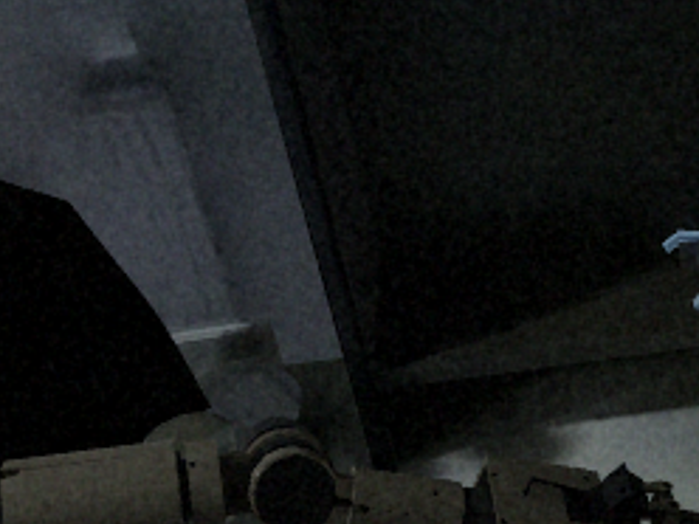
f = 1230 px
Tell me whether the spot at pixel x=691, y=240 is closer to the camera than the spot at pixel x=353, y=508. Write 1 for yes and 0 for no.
0
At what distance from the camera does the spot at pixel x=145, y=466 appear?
about 79.0 centimeters
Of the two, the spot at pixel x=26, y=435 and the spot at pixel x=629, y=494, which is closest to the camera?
the spot at pixel x=629, y=494
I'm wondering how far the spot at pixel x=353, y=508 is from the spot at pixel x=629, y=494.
about 17.7 centimeters
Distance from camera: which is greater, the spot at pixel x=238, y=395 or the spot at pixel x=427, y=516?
the spot at pixel x=238, y=395
